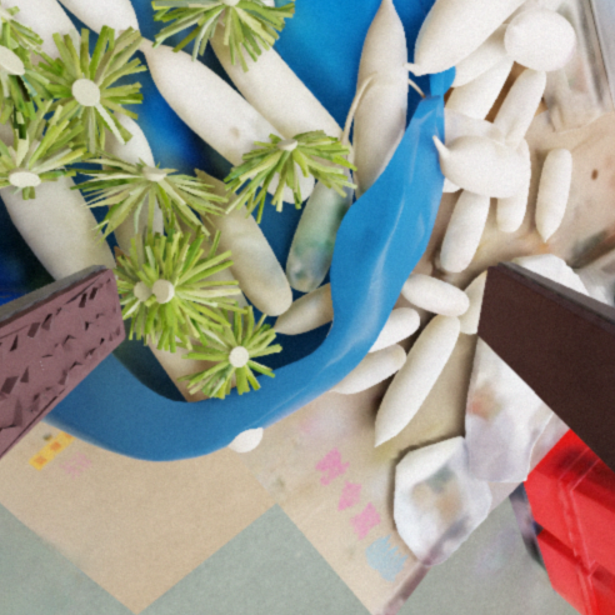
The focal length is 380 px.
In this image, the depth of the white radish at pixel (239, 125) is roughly 0.413 meters.
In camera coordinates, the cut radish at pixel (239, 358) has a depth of 0.404 meters.
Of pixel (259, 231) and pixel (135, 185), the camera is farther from pixel (259, 231).
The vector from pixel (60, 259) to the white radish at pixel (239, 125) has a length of 0.227 meters.
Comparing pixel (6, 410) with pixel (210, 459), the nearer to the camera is pixel (6, 410).
